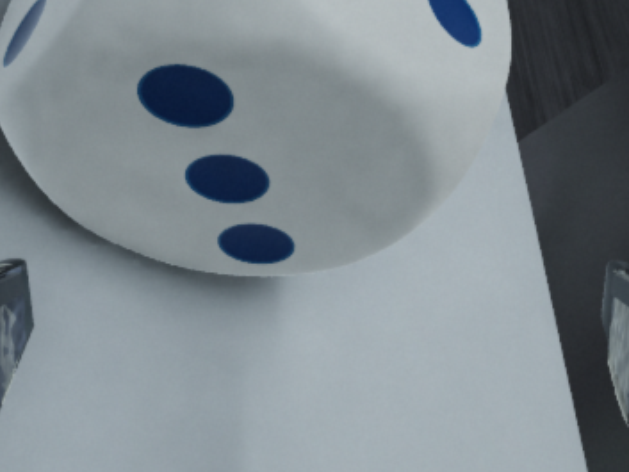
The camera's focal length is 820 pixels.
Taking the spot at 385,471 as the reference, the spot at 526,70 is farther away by 1694 millimetres.
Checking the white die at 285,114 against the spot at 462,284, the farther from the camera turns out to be the spot at 462,284.
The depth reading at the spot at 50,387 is 162 millimetres.
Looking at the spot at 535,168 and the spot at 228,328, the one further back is the spot at 535,168.
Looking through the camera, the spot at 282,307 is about 209 millimetres away.
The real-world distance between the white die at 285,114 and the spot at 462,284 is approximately 141 millimetres.
